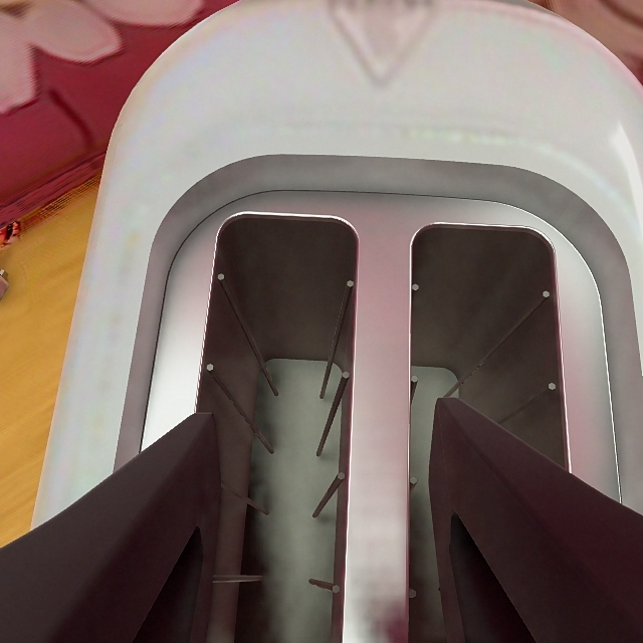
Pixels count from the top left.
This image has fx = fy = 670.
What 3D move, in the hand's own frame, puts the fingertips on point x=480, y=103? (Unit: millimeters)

Right by 33 millimeters, up by 29 millimeters, forward by 76 millimeters.

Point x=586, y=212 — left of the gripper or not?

Nope.

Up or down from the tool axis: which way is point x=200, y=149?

Up.

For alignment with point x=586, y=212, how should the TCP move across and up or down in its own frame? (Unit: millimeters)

Right by 53 millimeters, up by 12 millimeters.

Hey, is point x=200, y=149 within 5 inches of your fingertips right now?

Yep.

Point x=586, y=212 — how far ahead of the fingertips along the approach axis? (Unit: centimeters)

Roughly 5.9 centimeters.

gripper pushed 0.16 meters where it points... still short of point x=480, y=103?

Nope.

